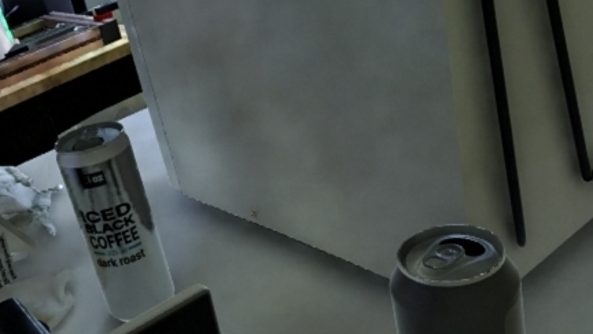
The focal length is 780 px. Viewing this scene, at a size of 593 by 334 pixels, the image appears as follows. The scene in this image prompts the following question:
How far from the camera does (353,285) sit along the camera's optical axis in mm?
613

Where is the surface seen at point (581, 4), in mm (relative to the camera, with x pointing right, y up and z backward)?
(187, 108, -537)

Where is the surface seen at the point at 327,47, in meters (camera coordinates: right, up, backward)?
(0.020, 0.080, -0.525)

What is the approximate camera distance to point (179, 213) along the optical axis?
0.78m

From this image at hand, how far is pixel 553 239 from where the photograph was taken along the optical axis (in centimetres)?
57.8

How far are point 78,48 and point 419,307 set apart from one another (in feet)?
3.73

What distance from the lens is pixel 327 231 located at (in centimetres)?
61.9

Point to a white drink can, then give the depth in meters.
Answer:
[81,164], 0.552 meters

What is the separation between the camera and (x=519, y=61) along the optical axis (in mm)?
502

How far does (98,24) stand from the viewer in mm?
1430

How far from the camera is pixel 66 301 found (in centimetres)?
65.7

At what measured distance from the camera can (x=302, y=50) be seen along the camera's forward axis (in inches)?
21.47

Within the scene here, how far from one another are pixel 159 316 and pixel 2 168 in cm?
84.2
